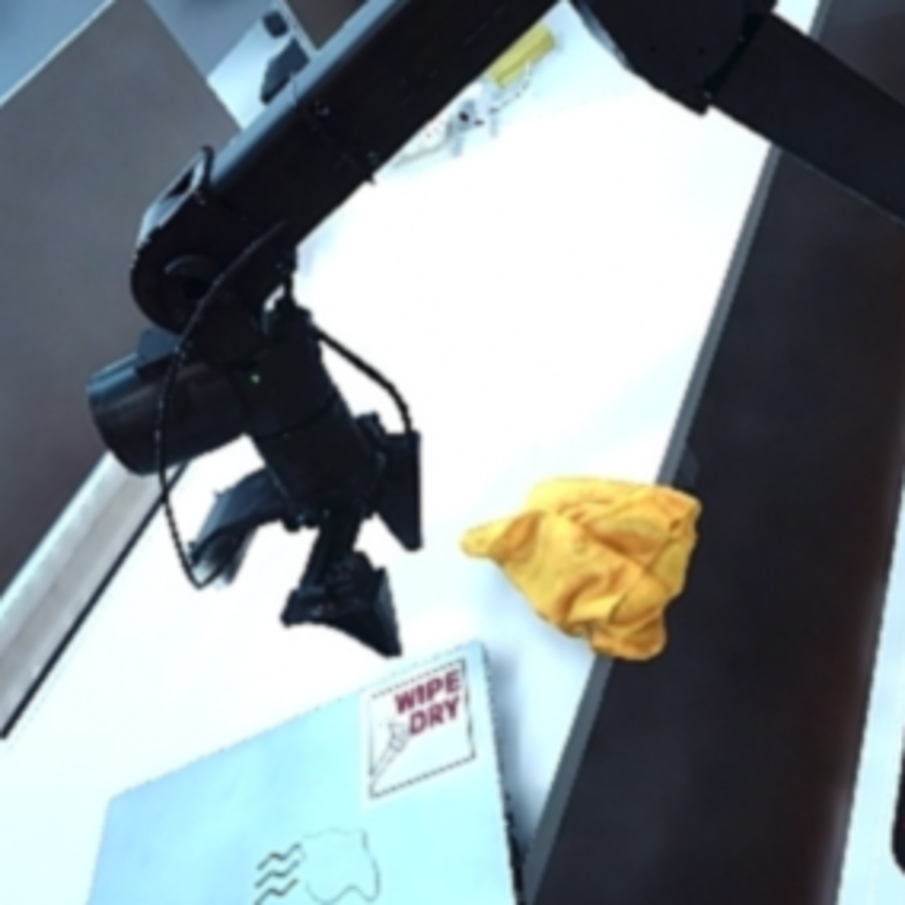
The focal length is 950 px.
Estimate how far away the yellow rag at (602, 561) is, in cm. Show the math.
True size: about 15.1 cm
Opposite edges: (475, 525), (681, 584)
Size in pixels = sqrt((681 - 475)^2 + (584 - 525)^2) = 214 px
Depth = focal length * true size / size in pixels = 950 * 15.1 / 214 = 67.0 cm
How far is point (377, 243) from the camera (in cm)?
117.2
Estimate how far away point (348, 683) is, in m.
0.715
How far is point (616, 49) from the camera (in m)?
0.417
